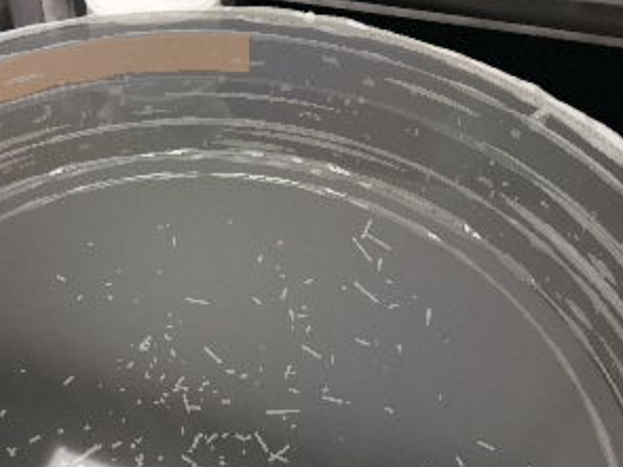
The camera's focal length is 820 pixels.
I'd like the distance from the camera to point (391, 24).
Point (391, 24) sits 21.7 inches from the camera.

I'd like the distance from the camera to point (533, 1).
Point (533, 1) sits 9.3 inches from the camera.

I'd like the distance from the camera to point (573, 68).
Point (573, 68) sits 20.5 inches from the camera.

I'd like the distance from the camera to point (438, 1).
Point (438, 1) sits 9.5 inches from the camera.

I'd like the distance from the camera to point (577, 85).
Point (577, 85) sits 20.0 inches from the camera.

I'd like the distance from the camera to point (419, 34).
Point (419, 34) sits 21.4 inches from the camera.

